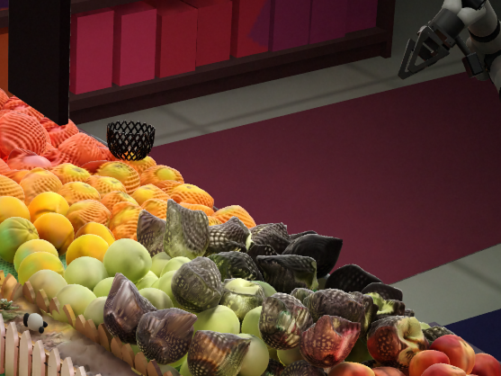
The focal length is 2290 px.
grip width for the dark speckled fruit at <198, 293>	8 cm
